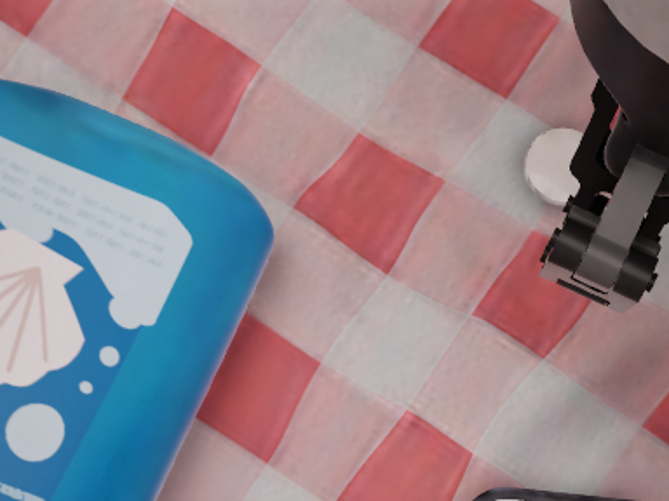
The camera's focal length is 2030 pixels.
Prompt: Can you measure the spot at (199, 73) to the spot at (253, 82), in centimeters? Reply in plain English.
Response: That's roughly 2.0 centimetres.

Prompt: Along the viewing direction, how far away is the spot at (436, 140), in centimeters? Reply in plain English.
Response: Its depth is about 75.1 centimetres.

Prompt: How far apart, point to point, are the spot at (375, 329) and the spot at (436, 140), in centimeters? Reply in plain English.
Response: The distance is about 7.7 centimetres.

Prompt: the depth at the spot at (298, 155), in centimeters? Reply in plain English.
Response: Its depth is about 74.6 centimetres.

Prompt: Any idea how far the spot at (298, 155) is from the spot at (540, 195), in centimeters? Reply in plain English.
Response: Just about 9.0 centimetres.

